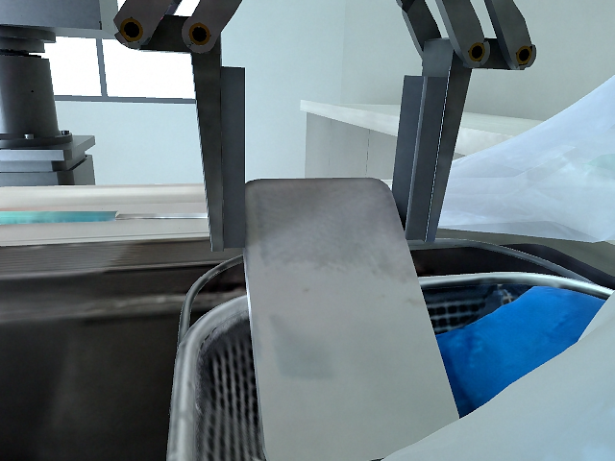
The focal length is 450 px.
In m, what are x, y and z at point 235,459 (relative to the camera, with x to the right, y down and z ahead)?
(-0.025, 0.079, 0.156)

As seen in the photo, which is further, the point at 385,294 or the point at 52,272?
the point at 52,272

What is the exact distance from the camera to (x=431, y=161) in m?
0.168

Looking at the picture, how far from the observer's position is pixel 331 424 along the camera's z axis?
5.42 inches

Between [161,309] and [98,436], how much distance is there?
88 mm

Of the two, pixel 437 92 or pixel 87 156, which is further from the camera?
pixel 87 156

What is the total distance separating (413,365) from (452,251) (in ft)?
0.452

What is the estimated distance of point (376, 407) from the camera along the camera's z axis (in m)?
0.143

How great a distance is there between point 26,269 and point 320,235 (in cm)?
15.6

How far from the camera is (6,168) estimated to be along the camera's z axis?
58.7 centimetres

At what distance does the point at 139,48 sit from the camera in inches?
5.11

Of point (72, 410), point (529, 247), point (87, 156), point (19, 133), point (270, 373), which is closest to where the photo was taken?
point (270, 373)

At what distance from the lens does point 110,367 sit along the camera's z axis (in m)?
0.242

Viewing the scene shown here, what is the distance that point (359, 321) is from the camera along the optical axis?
157 millimetres

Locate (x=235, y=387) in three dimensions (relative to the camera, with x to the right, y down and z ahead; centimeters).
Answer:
(-3.0, 6.5, 18.7)

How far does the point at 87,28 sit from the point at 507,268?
55.1 cm

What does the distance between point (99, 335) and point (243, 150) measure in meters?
0.146

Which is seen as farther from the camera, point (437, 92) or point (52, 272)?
point (52, 272)

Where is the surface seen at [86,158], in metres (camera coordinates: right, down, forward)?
(-0.341, -0.111, 0.698)

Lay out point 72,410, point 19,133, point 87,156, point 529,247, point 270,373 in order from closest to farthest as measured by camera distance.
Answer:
point 270,373 < point 72,410 < point 529,247 < point 19,133 < point 87,156

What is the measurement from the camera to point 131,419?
257 mm

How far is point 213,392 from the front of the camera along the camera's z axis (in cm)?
17.4

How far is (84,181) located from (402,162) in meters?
0.615
